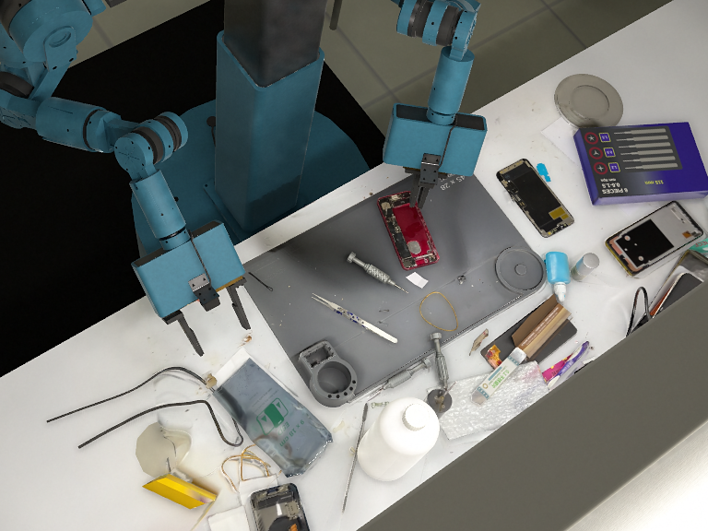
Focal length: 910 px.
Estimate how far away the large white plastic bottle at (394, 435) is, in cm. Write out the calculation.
True size ≈ 7.9 cm
Opposite edges: (377, 418), (418, 459)
Size in the image = √((418 − 377)² + (459 − 418)²) = 58 px
Distance from the camera = focal length × true size / size in the image = 910 × 7.9 / 58 = 123.9 cm
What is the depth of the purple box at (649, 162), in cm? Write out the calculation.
True size ≈ 21.0 cm
Opposite edges: (581, 167), (701, 159)
Size in the image = √((701 − 581)² + (167 − 159)²) = 120 px
Distance from the camera = focal length × true size / size in the image = 910 × 21.0 / 120 = 159.2 cm
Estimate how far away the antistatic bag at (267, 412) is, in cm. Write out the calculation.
True size ≈ 20.2 cm
Opposite edges: (222, 366), (314, 460)
Size in the image = √((314 − 222)² + (460 − 366)²) = 132 px
Distance from the camera = focal length × true size / size in the image = 910 × 20.2 / 132 = 139.3 cm
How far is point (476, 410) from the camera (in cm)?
140.6
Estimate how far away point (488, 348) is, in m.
1.454
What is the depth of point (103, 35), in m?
2.559
